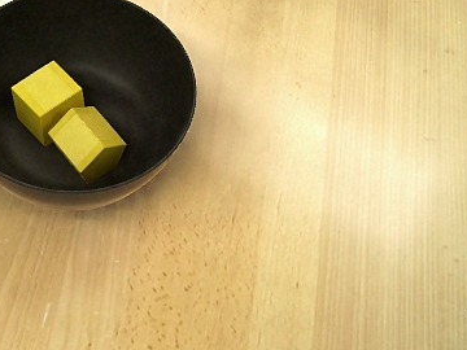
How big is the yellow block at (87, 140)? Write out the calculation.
Real span ≈ 5.2 cm
Endpoints: (65, 114), (111, 169)
Span in the image = √((111 − 65)² + (169 − 114)²) = 72 px
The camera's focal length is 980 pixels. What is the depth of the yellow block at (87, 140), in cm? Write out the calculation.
Depth = focal length × real span / span in the image = 980 × 5.2 / 72 = 70.8 cm
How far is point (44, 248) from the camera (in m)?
0.67
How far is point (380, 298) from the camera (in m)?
0.67
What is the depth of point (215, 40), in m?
0.79
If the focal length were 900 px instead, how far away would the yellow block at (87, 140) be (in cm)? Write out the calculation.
Depth = focal length × real span / span in the image = 900 × 5.2 / 72 = 65.0 cm
